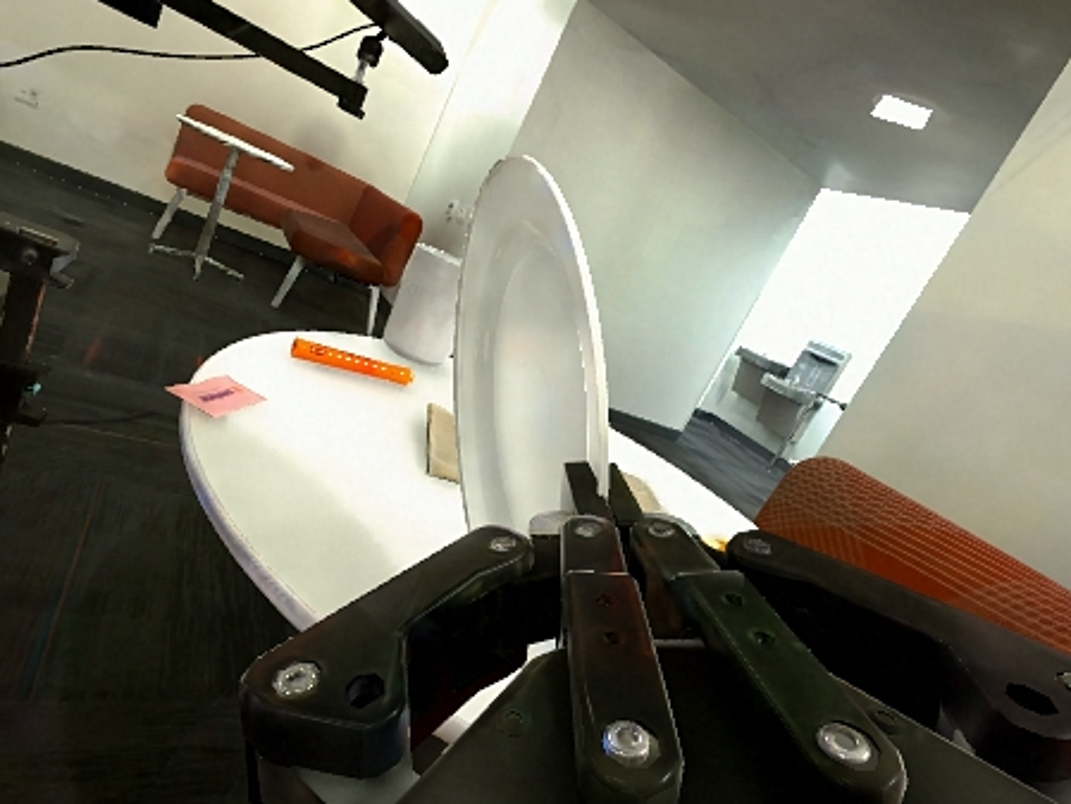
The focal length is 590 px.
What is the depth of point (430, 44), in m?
0.732
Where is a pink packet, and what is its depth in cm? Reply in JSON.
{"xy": [208, 397], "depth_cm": 38.9}
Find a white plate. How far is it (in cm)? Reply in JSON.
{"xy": [556, 356], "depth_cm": 21.0}
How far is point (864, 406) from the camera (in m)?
1.393
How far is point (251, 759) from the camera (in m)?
0.086
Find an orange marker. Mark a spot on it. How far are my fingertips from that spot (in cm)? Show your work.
Where the fingertips would meet: pixel (588, 495), depth ≈ 17.1 cm
Orange marker: pixel (378, 370), depth ≈ 56.8 cm
Forward = object depth − fingertip depth = 56.8 − 17.1 = 39.7 cm
Right of the fingertips ≈ -14.1 cm
Down from the fingertips ≈ -4.6 cm
Total distance = √(forward² + right² + down²) = √(39.7² + (-14.1)² + (-4.6)²) = 42.4 cm
